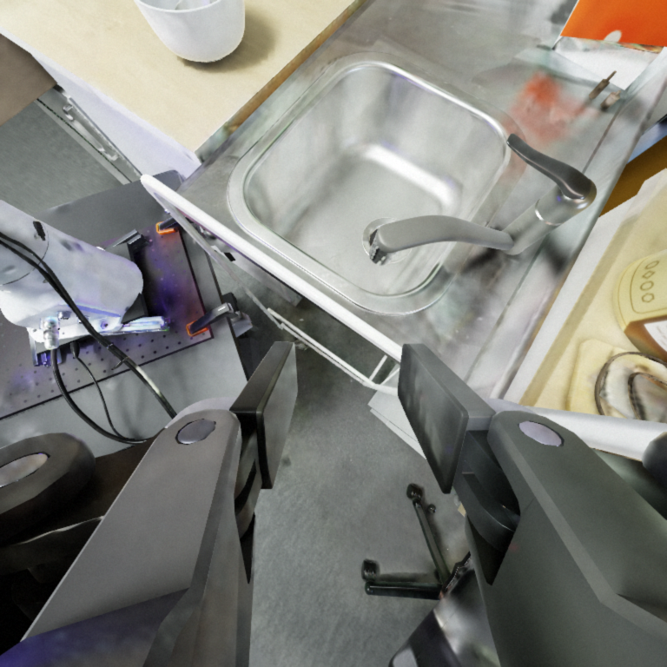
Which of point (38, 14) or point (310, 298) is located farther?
point (38, 14)

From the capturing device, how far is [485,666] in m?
0.598

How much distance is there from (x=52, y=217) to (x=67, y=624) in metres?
0.874

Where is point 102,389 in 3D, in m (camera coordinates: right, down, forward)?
(-0.470, 0.114, 0.445)

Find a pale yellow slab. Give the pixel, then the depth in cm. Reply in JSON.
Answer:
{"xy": [591, 365], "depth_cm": 29.3}

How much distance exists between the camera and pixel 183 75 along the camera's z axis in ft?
1.306

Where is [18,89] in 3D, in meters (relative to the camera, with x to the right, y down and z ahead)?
(-0.775, -0.600, 0.540)

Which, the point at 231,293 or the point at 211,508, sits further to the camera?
the point at 231,293

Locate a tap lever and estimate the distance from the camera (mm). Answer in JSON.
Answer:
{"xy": [571, 180], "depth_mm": 238}

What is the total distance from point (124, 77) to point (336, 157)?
1.341 ft

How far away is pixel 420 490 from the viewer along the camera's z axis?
41.71 inches

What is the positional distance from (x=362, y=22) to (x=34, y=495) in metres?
0.765

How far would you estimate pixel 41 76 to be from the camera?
1.818 ft

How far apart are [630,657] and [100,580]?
0.129ft

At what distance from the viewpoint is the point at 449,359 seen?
307mm

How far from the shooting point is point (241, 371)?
45.5 centimetres

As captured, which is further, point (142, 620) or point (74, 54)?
point (74, 54)

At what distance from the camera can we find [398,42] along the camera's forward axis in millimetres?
426

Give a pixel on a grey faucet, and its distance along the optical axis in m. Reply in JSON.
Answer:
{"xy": [425, 227], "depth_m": 0.188}

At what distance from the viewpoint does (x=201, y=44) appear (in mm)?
360
